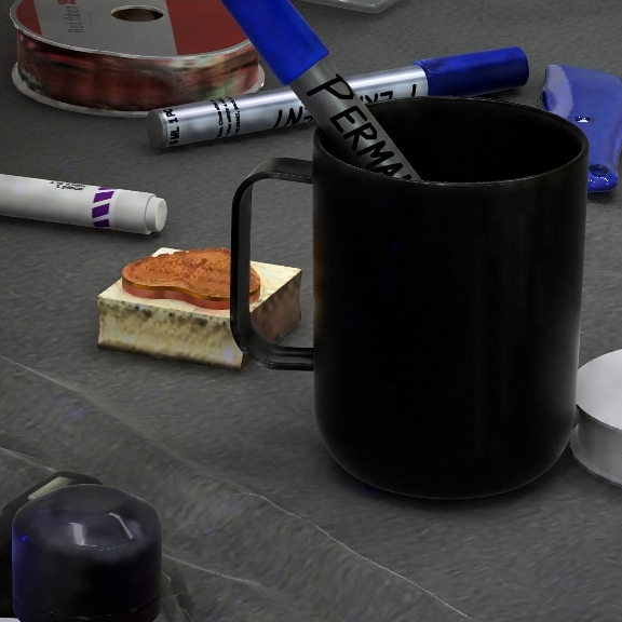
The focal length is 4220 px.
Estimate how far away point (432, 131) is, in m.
1.30
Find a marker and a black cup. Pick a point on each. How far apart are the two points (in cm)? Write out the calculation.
Marker: pixel (324, 95), depth: about 126.3 cm
Black cup: pixel (488, 261), depth: about 123.6 cm
Difference across the image: about 7.0 cm
Depth difference = 126.3 - 123.6 = 2.7 cm
Total distance = sqrt(difference across the image^2 + depth difference^2) = sqrt(7.0^2 + 2.7^2) = 7.5 cm
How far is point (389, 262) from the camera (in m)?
1.24
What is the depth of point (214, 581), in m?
1.20
